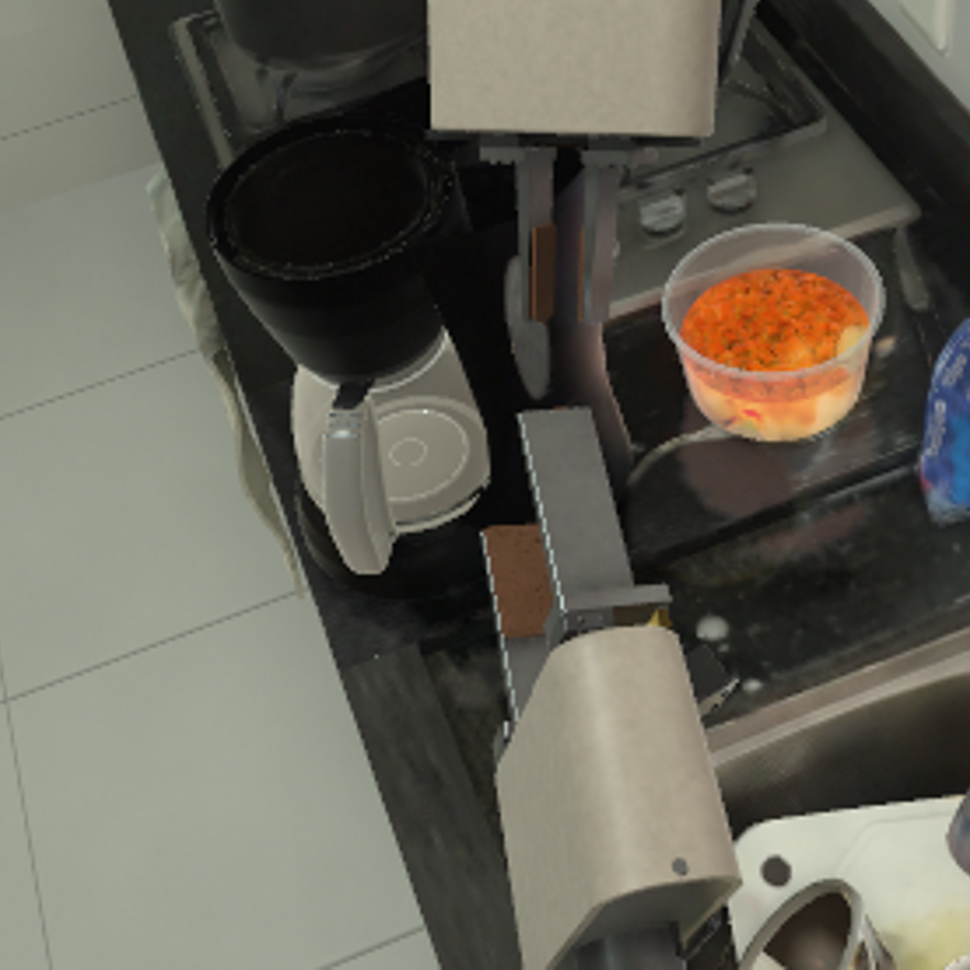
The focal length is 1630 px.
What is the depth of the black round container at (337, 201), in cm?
98.3
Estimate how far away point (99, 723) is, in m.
2.225
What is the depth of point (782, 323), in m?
1.228
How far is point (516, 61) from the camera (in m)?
0.808
